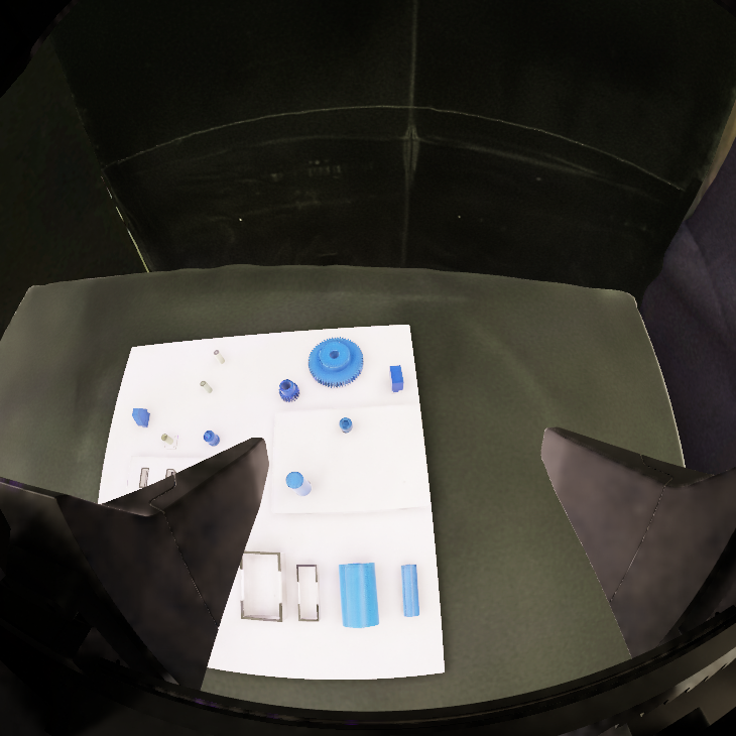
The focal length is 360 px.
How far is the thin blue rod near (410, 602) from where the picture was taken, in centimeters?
I'd say 27 cm.
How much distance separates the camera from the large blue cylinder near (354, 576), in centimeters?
The large blue cylinder near (354, 576) sits about 27 cm away.
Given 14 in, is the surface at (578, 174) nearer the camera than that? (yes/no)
No
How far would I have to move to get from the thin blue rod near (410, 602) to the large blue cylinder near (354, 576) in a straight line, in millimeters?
Looks like 58 mm.
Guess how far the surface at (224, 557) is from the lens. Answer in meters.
The surface at (224, 557) sits about 0.07 m away.
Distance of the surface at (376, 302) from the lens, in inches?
Looks like 18 in.
